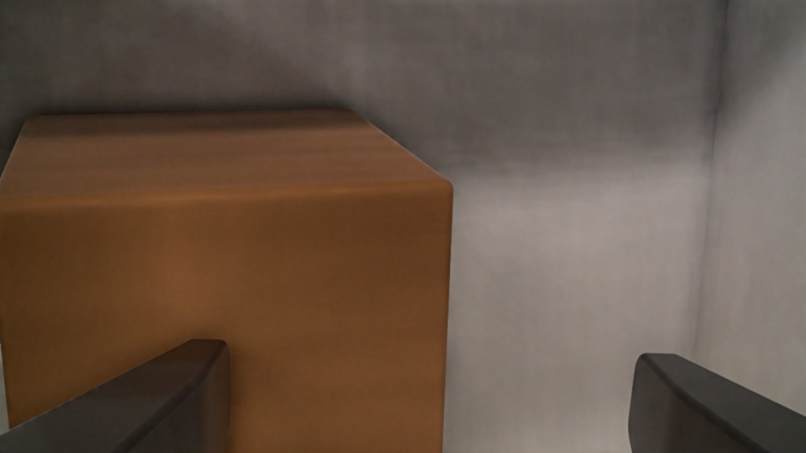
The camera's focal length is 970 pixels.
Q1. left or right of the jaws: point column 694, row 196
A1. Right for point column 694, row 196.

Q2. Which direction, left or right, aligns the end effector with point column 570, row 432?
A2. Point column 570, row 432? right.

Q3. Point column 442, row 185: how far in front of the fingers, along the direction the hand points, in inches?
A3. Around 0.3 inches to go.

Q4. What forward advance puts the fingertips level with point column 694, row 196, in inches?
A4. About 2.9 inches, forward only.

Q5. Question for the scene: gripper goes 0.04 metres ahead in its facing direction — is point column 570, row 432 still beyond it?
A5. Yes

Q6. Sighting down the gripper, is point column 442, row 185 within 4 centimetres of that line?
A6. Yes

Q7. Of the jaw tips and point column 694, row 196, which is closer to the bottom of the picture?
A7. The jaw tips are closer to the bottom edge than point column 694, row 196.

